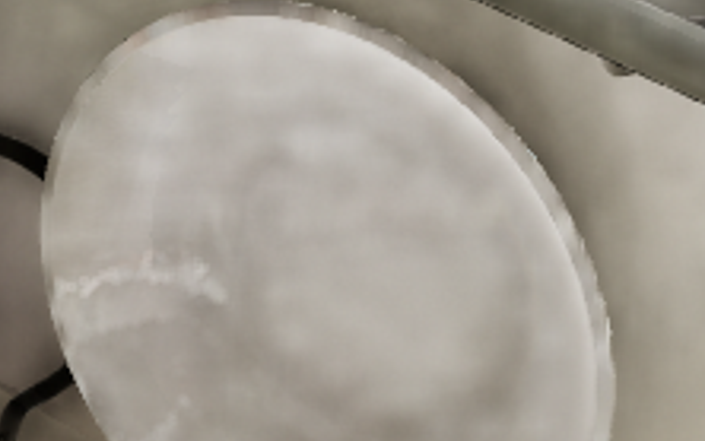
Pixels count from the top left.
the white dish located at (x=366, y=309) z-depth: 0.264 m.
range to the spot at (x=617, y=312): 0.236 m.
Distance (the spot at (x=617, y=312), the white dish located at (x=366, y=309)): 0.059 m.
